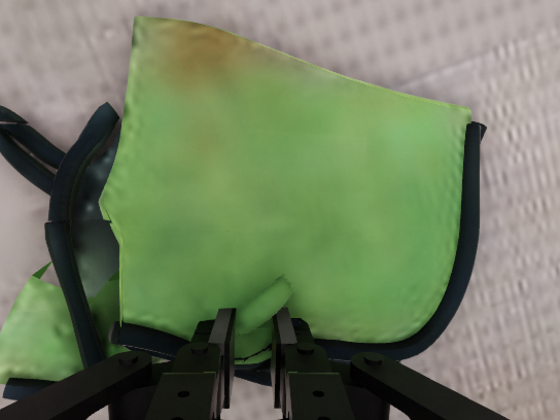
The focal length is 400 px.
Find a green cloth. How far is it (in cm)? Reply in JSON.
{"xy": [220, 187], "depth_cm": 14.3}
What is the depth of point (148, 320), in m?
0.150
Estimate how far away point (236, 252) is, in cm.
14.8
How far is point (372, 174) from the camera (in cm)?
14.8
